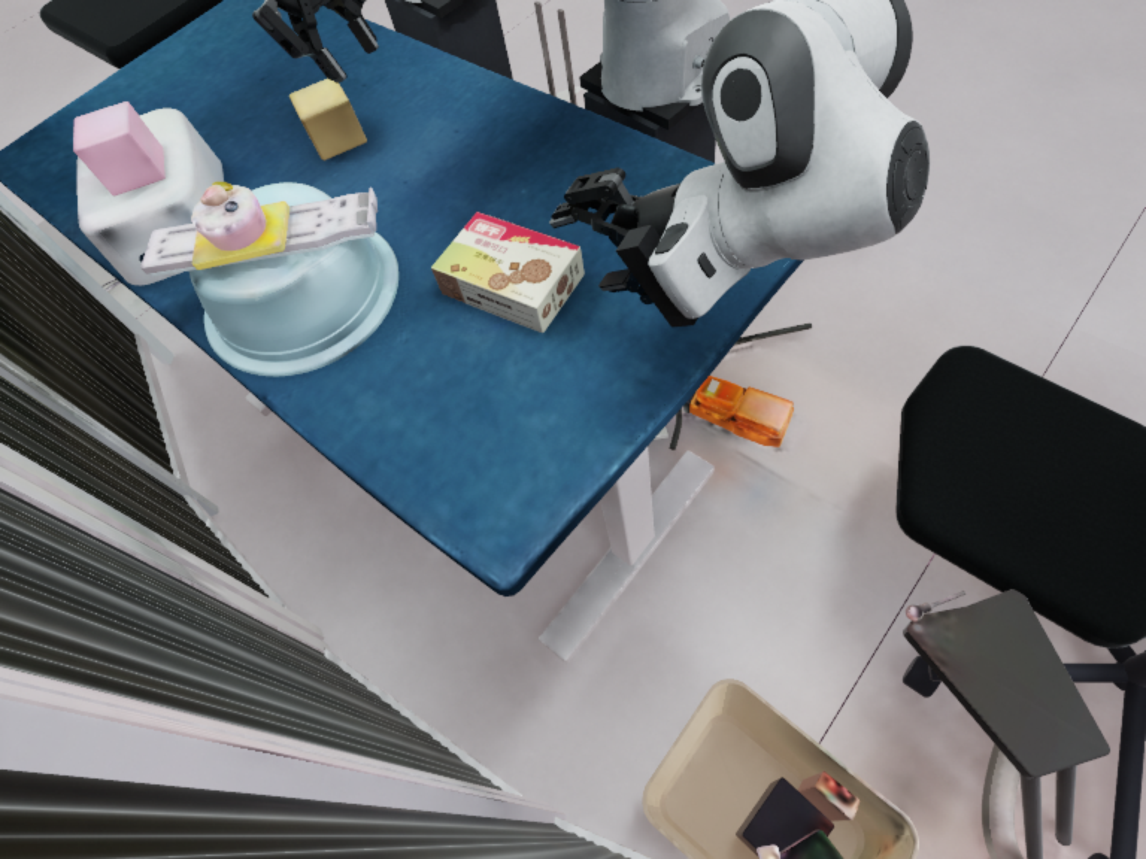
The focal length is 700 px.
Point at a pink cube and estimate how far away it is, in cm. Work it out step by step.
Position in the image: (127, 139)
Edges: (82, 161), (155, 136)
Size in the image = sqrt((155 - 82)**2 + (161 - 136)**2) = 77 px
Physical size ~ 9.7 cm
Distance from the camera = focal length * physical size / size in the image = 700 * 9.7 / 77 = 88.2 cm
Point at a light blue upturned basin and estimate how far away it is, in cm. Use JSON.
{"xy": [309, 322], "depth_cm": 80.7}
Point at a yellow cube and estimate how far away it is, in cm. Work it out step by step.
Position in the image: (333, 114)
Edges: (306, 129), (351, 106)
Size in the image = sqrt((351 - 306)**2 + (129 - 106)**2) = 51 px
Physical size ~ 7.1 cm
Distance from the camera = focal length * physical size / size in the image = 700 * 7.1 / 51 = 97.5 cm
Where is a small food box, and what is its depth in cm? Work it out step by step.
Position in the image: (490, 254)
Edges: (447, 246), (570, 293)
Size in the image = sqrt((570 - 447)**2 + (293 - 246)**2) = 132 px
Physical size ~ 15.8 cm
Distance from the camera = focal length * physical size / size in the image = 700 * 15.8 / 132 = 83.8 cm
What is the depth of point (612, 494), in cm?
110.1
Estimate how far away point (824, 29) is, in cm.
45.0
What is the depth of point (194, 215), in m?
0.746
